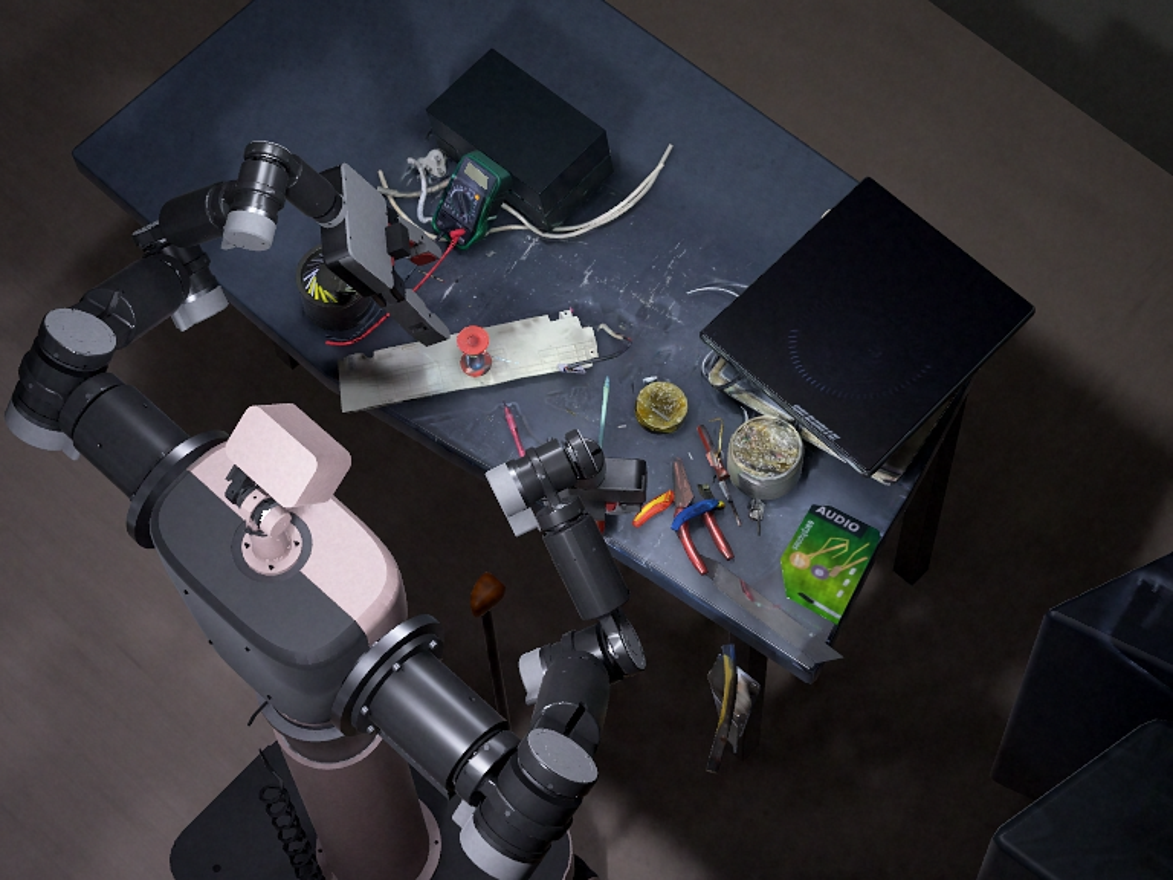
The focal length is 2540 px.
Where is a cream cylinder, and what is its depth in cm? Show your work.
Pixel: (753, 448)
Opposite edges: (765, 415), (765, 499)
Apparent size = 499 - 415 = 84 px
True size ≈ 11.4 cm
Depth = focal length * true size / apparent size = 2540 * 11.4 / 84 = 344.7 cm
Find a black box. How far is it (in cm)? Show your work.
Pixel: (546, 179)
Opposite edges: (450, 85), (592, 193)
Apparent size = sqrt((592 - 450)^2 + (193 - 85)^2) = 178 px
True size ≈ 25.4 cm
Depth = focal length * true size / apparent size = 2540 * 25.4 / 178 = 362.4 cm
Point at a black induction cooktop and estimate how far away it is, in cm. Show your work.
Pixel: (891, 323)
Opposite edges: (791, 246), (946, 401)
Apparent size = sqrt((946 - 791)^2 + (401 - 246)^2) = 219 px
True size ≈ 30.9 cm
Depth = focal length * true size / apparent size = 2540 * 30.9 / 219 = 358.4 cm
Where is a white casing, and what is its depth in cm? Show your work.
Pixel: (405, 370)
Opposite edges: (339, 382), (620, 334)
Apparent size = sqrt((620 - 339)^2 + (382 - 334)^2) = 285 px
True size ≈ 39.7 cm
Depth = focal length * true size / apparent size = 2540 * 39.7 / 285 = 353.8 cm
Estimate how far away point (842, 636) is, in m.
4.285
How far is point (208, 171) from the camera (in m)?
3.717
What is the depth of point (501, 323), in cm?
358.9
